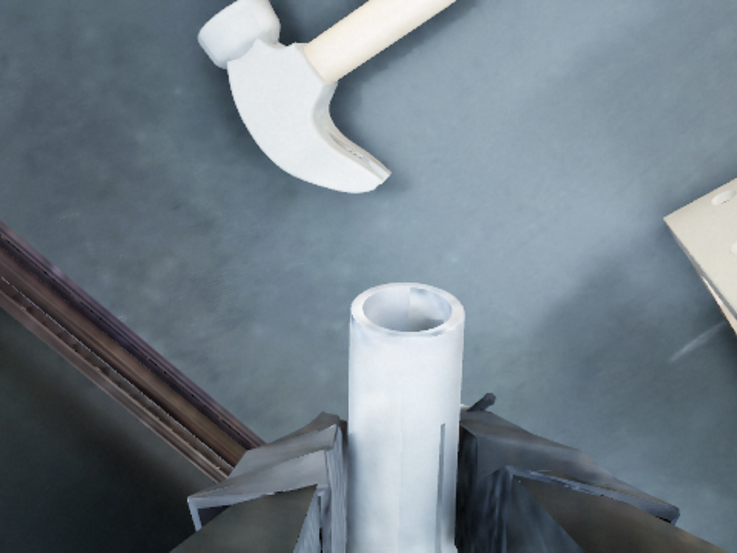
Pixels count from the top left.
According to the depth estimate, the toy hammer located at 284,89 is 20.3 centimetres from the camera.
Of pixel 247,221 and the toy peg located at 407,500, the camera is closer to the toy peg located at 407,500.
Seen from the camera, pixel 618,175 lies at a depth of 22.3 centimetres.
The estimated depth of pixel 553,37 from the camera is 21.0 centimetres.
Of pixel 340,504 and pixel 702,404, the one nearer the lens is pixel 340,504.
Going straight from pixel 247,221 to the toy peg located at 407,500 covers 18.5 centimetres.
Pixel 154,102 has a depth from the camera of 24.0 centimetres.
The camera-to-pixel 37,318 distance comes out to 26.7 centimetres.
